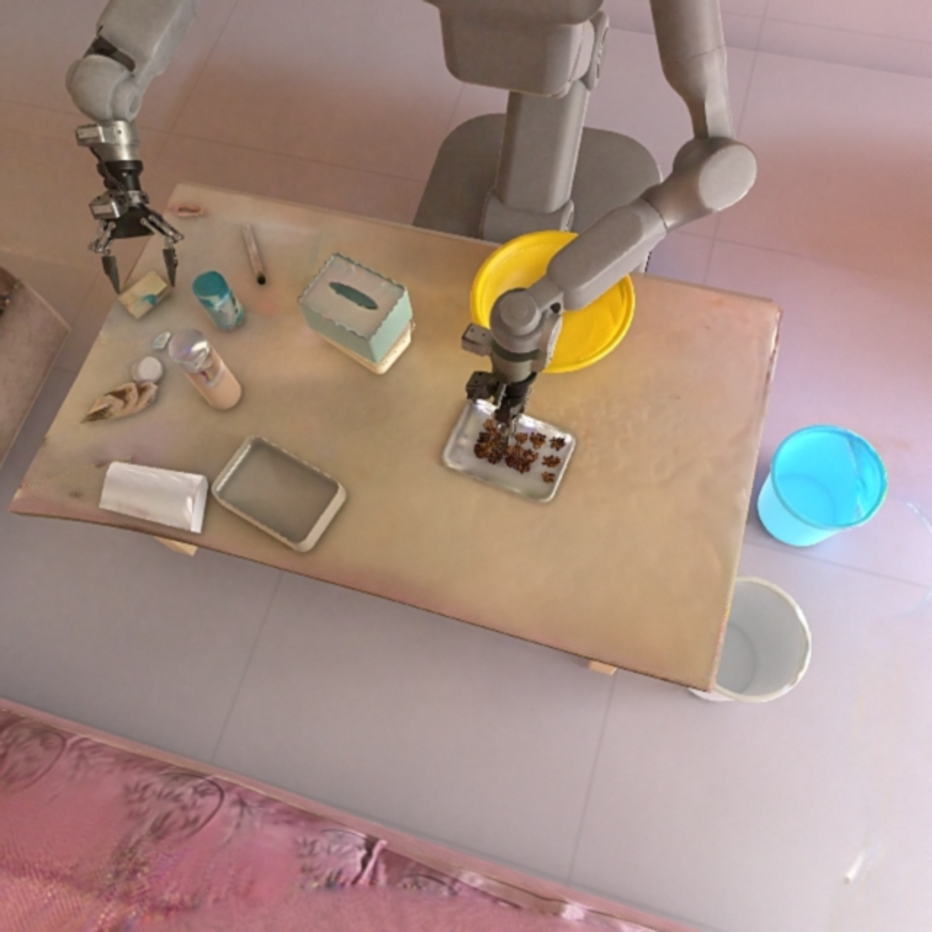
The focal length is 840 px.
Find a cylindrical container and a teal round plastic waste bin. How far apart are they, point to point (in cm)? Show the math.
Cylindrical container: pixel (208, 385), depth ~ 150.9 cm
Teal round plastic waste bin: pixel (827, 500), depth ~ 197.8 cm
Difference across the image ~ 133.3 cm
Depth difference = 197.8 - 150.9 = 46.9 cm
Straight-line distance = sqrt(difference across the image**2 + depth difference**2) = sqrt(133.3**2 + 46.9**2) = 141.3 cm
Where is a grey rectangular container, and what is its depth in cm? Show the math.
Pixel: (284, 479)
Edges: (228, 461), (328, 522)
Size in the image = sqrt((328 - 228)**2 + (522 - 461)**2) = 117 px
Real size ~ 22.0 cm
Depth = focal length * real size / size in the image = 840 * 22.0 / 117 = 157.9 cm
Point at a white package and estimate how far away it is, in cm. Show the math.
Pixel: (153, 501)
Edges: (105, 482), (205, 505)
Size in the image = sqrt((205 - 105)**2 + (505 - 482)**2) = 103 px
Real size ~ 18.7 cm
Depth = focal length * real size / size in the image = 840 * 18.7 / 103 = 152.5 cm
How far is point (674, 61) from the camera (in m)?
1.152
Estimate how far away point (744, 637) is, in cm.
187.9
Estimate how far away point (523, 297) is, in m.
1.211
